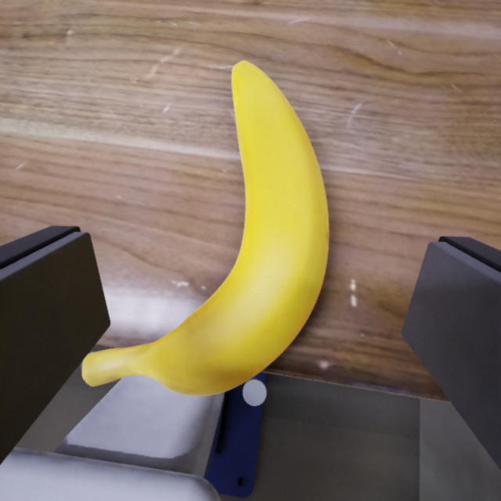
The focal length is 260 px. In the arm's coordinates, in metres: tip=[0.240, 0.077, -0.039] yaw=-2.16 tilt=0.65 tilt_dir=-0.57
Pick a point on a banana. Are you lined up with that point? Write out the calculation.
Banana: pixel (237, 322)
Going straight down, the gripper lands at: (256, 295)
Offset right in the image ≈ -0.007 m
Offset up in the image ≈ -0.009 m
Image right, in the arm's axes = (cos(yaw), sin(yaw)) = (cos(-2.16), sin(-2.16)) = (-0.556, -0.831)
Image up, in the arm's axes = (-sin(yaw), cos(yaw)) = (0.831, -0.556)
Move = offset right × image right + offset up × image up = -0.007 × (-0.556, -0.831) + (-0.009) × (0.831, -0.556) = (-0.004, 0.011) m
Goal = tip + move = (0.240, 0.077) + (-0.004, 0.011) = (0.236, 0.088) m
Distance to move = √((-0.004)² + 0.011²) = 0.012 m
Lined up (within 0.02 m)? 0.012 < 0.02, so yes
